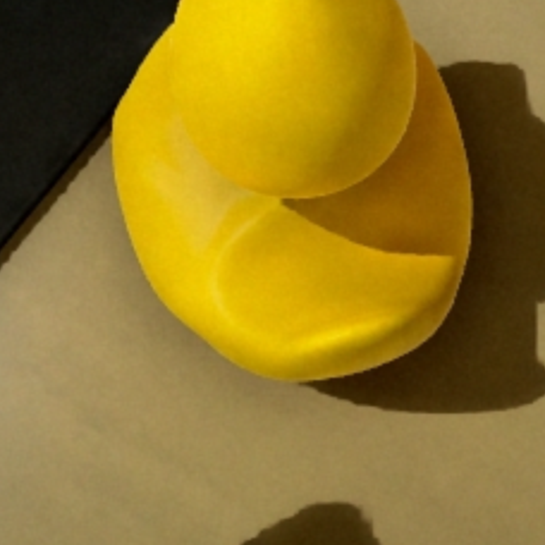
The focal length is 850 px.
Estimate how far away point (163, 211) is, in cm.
14.1
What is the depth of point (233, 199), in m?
0.137
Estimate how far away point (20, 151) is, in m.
0.166
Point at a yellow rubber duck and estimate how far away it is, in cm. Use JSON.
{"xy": [223, 170], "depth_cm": 11.8}
